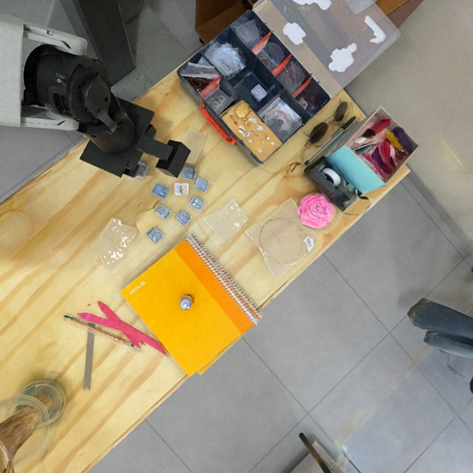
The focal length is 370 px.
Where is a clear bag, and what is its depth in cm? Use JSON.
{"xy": [285, 223], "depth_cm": 68.5}
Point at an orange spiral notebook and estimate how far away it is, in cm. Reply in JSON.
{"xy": [202, 279], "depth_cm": 63.9}
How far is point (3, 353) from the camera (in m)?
0.610
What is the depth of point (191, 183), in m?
0.670
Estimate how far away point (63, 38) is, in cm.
35.0
